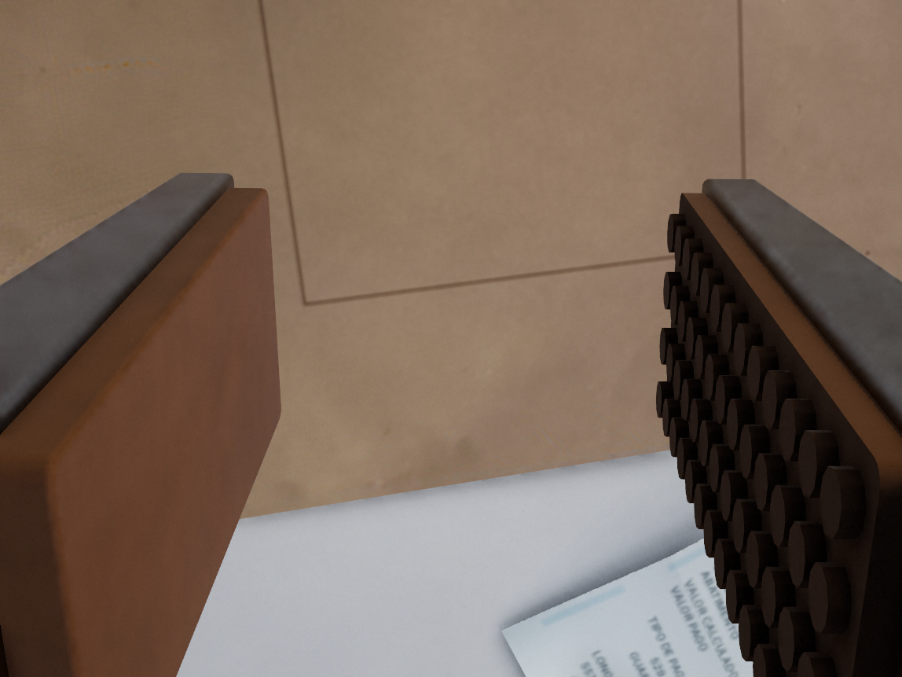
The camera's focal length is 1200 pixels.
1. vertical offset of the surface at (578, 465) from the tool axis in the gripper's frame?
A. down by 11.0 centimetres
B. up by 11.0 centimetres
A
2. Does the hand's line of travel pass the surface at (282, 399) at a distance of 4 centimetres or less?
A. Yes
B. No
B
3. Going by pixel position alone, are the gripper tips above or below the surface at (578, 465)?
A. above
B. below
A
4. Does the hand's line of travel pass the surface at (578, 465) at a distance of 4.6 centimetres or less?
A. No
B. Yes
A
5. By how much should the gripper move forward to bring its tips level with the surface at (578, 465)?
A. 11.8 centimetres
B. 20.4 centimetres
B
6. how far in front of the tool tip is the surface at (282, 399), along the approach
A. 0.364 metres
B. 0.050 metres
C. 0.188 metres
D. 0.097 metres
C
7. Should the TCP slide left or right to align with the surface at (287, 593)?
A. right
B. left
B
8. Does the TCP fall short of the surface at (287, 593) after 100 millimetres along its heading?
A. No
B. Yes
B
